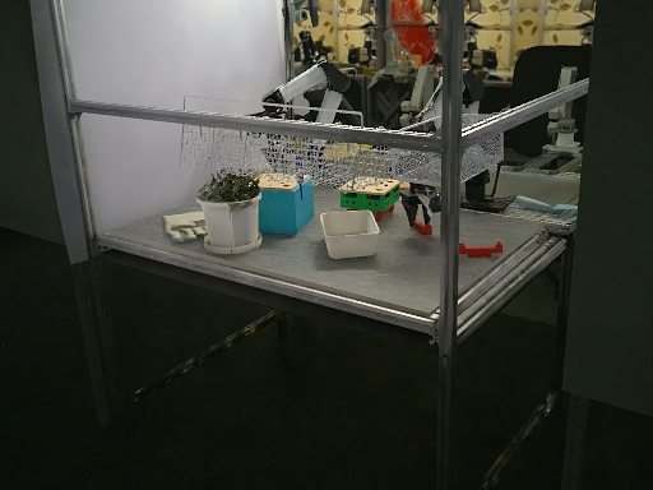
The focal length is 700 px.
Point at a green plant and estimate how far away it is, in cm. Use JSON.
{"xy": [235, 200], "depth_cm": 188.2}
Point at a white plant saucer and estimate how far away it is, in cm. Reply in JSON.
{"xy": [214, 250], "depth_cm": 191.3}
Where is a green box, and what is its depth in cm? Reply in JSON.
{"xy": [364, 202], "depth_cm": 209.9}
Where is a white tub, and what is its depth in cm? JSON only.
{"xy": [361, 235], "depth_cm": 181.5}
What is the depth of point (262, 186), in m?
2.024
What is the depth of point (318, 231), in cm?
205.6
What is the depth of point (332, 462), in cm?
225.1
